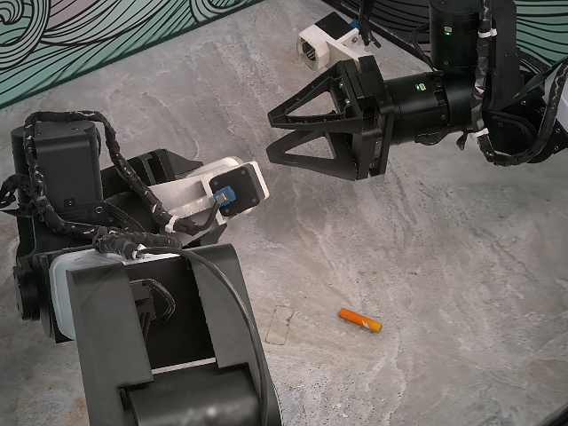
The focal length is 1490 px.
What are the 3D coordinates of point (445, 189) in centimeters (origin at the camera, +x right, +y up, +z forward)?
(17.4, 2.5, 161.0)

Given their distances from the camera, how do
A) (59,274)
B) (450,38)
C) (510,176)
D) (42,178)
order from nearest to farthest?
(59,274)
(42,178)
(450,38)
(510,176)

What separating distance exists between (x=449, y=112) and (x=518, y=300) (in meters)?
0.253

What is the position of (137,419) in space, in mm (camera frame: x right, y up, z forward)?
(-75, -105, 756)

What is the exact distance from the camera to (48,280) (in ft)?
3.205

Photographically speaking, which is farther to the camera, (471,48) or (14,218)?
(14,218)

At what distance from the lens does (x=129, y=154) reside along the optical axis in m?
1.620

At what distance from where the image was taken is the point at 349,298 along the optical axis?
1461 mm

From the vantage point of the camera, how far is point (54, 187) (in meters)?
1.030

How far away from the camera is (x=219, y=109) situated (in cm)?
169.9

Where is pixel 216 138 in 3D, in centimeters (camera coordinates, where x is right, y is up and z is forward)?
(-7.5, 8.2, 165.4)

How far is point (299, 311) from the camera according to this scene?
144.1cm

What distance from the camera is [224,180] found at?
109.6 cm

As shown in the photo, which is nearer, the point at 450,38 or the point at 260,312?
the point at 450,38

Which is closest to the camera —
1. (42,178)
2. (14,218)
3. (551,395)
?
(42,178)

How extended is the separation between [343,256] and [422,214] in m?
0.114

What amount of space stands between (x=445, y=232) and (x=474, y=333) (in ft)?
0.498

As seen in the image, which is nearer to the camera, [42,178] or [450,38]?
[42,178]

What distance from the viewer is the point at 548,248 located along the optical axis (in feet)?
5.063

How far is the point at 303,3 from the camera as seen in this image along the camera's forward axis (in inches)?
74.66

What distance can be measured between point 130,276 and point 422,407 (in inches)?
23.45

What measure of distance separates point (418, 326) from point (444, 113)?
0.761ft

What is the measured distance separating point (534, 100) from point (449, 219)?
323mm
